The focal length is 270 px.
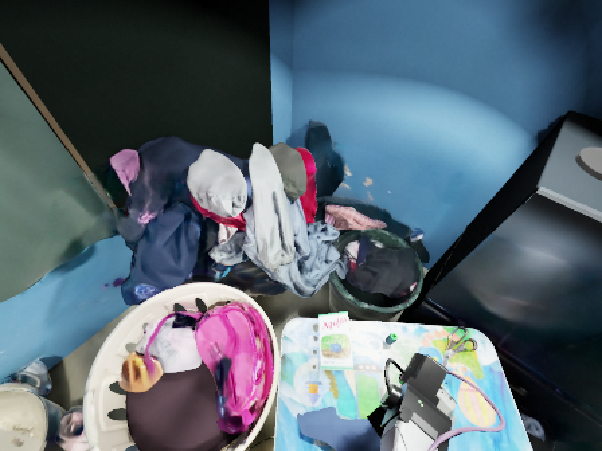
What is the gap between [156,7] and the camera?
0.720m

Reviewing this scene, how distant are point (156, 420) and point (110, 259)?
0.671m

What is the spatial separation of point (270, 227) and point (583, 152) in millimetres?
768

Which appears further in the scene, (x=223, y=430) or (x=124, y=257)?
(x=124, y=257)

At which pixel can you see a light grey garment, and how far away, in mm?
(266, 223), 801 mm

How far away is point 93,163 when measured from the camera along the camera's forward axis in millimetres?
803

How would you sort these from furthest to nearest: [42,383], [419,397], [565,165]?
1. [42,383]
2. [565,165]
3. [419,397]

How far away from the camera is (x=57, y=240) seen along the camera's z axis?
839 mm

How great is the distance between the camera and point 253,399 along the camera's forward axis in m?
0.668

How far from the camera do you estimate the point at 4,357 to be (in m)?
0.959

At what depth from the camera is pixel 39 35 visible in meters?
0.579

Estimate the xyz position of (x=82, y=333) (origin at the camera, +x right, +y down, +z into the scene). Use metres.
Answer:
(-0.967, 0.476, 1.183)

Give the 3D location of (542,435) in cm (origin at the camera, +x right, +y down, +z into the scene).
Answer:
(76.8, 67.3, 90.5)

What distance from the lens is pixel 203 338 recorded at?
798mm

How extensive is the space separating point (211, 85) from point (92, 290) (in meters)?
0.947

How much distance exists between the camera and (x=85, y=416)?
1.958ft

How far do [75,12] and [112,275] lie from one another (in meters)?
0.926

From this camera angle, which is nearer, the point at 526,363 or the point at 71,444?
the point at 526,363

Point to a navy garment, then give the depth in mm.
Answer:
[159,255], 766 mm

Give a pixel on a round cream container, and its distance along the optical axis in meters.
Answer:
(28, 428), 0.884 meters
